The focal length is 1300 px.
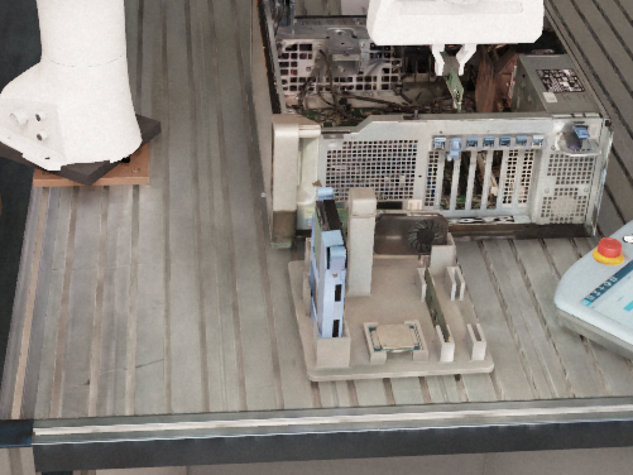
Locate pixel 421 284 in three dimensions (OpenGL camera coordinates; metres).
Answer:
(0.124, -0.056, -1.535)

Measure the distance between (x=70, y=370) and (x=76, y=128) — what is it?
15.98 inches

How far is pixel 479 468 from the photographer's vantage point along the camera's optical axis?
2033 mm

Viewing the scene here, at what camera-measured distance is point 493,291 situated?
5.175ft

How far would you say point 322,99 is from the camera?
1902mm

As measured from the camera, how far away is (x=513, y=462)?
2.306m

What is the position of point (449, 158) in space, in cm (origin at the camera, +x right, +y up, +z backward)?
(16.4, 9.8, -160.4)

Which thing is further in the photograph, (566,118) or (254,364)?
(566,118)

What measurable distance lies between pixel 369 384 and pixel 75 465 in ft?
1.076

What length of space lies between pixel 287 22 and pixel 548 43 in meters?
0.401

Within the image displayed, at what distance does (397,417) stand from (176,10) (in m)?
1.051

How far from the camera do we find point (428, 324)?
150.8 centimetres

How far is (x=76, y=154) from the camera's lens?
1.722 meters

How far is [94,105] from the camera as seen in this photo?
5.576 feet

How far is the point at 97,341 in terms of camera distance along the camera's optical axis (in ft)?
4.884

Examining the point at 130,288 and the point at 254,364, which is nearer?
the point at 254,364

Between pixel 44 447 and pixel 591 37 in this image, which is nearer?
pixel 44 447
